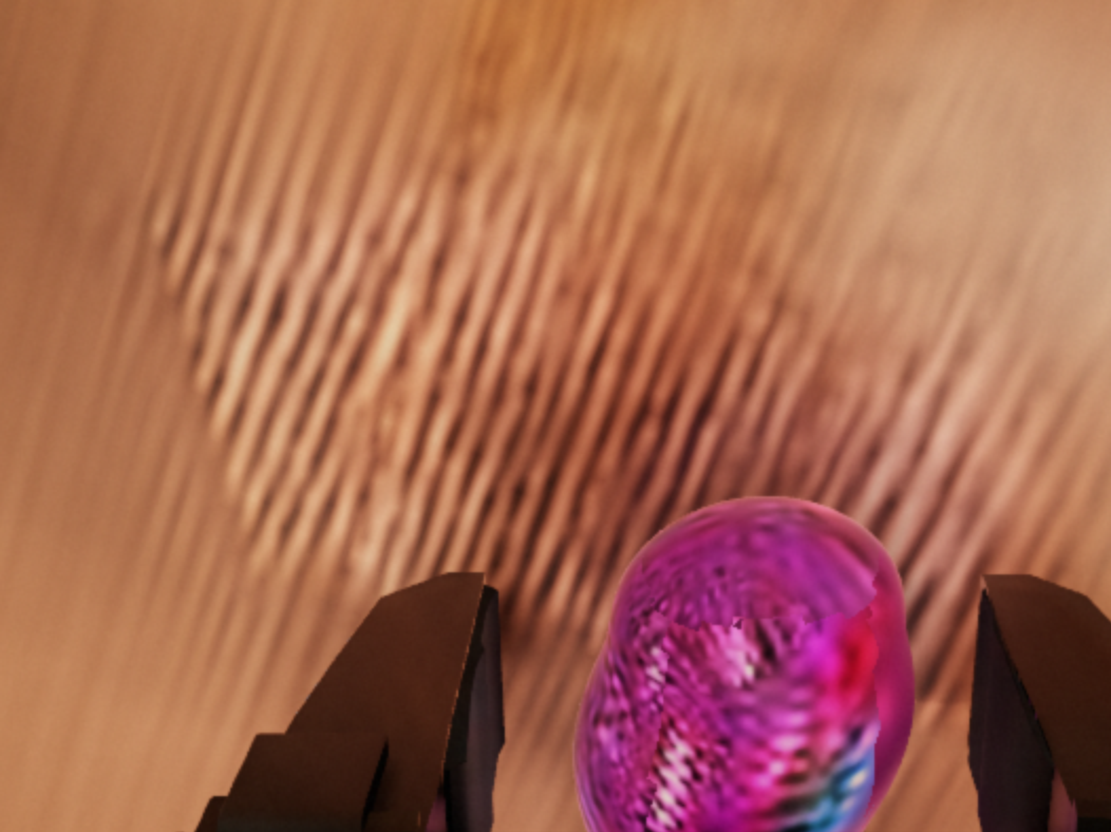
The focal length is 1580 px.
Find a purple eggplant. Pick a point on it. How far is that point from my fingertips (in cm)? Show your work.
Where the fingertips would meet: pixel (727, 654), depth ~ 17.7 cm
Purple eggplant: pixel (780, 691), depth ~ 14.6 cm
Ahead = object depth - fingertip depth = 14.6 - 17.7 = -3.1 cm
Right of the fingertips ~ 0.4 cm
Down from the fingertips ~ -0.1 cm
Distance = sqrt(ahead**2 + right**2 + down**2) = sqrt((-3.1)**2 + 0.4**2 + (-0.1)**2) = 3.1 cm
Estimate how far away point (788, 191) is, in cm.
16.3
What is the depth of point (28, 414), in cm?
17.3
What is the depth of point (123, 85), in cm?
16.0
